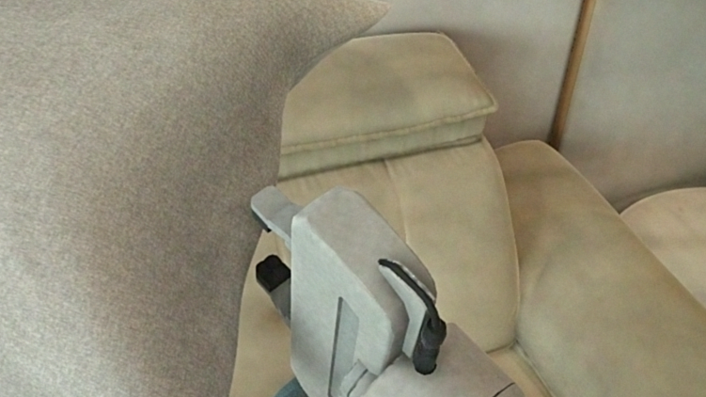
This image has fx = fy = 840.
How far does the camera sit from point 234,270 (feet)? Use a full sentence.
From the viewpoint of this photo, point 234,270 is 1.6 feet away.
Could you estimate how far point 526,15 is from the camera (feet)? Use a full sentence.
Measured from the camera, point 526,15 is 5.1 feet away.
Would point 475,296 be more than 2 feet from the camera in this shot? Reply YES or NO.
YES
